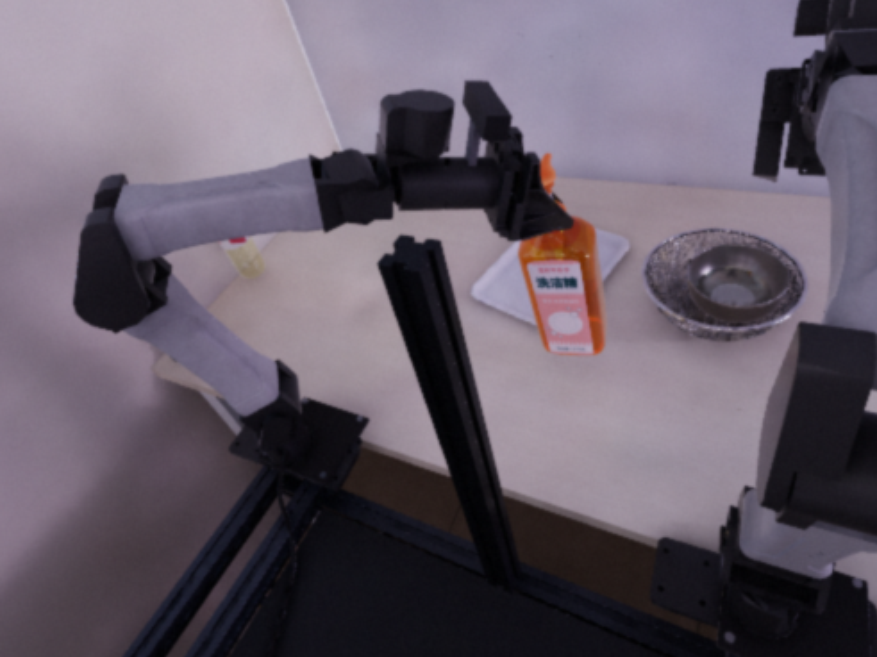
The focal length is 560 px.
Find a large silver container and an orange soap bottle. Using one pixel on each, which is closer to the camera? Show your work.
Large silver container: at (672, 316), depth ≈ 80.1 cm
Orange soap bottle: at (563, 279), depth ≈ 68.2 cm
Comparison: 68.2 < 80.1
Closer: orange soap bottle
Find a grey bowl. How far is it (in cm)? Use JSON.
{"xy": [715, 270], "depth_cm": 88.5}
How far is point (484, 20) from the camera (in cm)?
104.8
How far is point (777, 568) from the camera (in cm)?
48.4
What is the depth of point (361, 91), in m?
1.29
